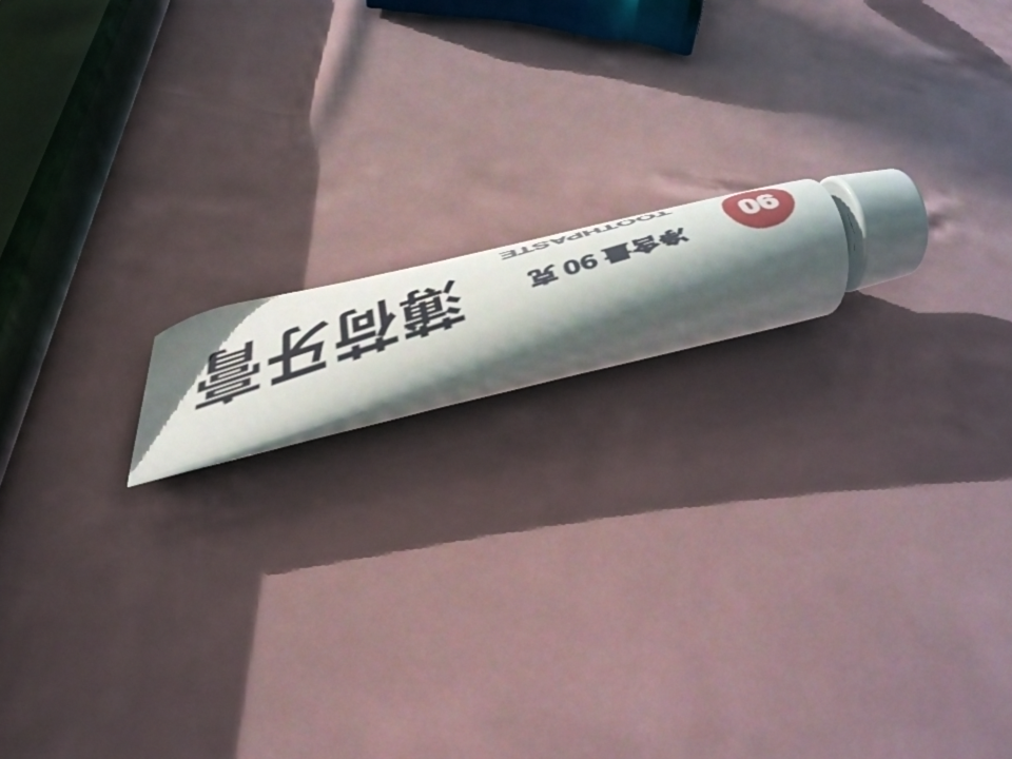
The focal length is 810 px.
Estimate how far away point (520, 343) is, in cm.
16.9
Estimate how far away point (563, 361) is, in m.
0.172
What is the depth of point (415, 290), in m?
0.179
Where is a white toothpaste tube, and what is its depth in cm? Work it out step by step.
Position in the image: (760, 244)
Edge pixels: (142, 404), (844, 231)
Size in the image = √((844 − 142)² + (404 − 231)²) = 723 px
Actual size ≈ 15.4 cm
Distance = focal length × actual size ÷ size in the image = 810 × 15.4 ÷ 723 = 17.3 cm
